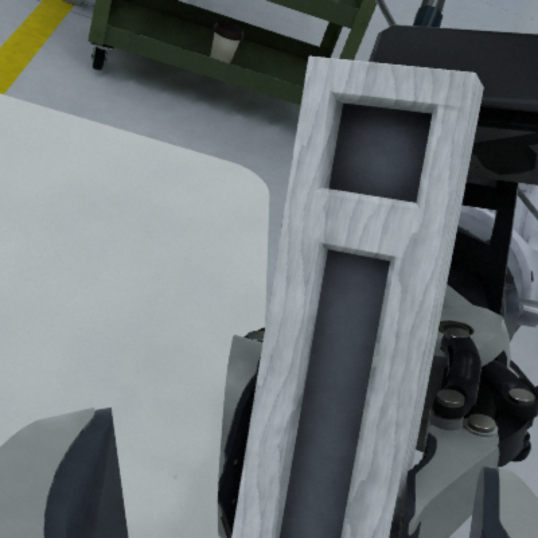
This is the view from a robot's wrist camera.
1. With a tolerance of 1.5 cm, is the gripper pointed at the wood-grain post at pixel column 363, row 369?
(a) Yes (b) No
b
2. Is the point at column 487, row 335 to the gripper's left or to its right?
(a) left (b) right
b
3. Along the line the hand is pointing, how far ahead of the fingertips does the wood-grain post at pixel column 363, row 369 lie?
(a) 13.2 cm (b) 3.3 cm (c) 6.6 cm (d) 1.6 cm
c
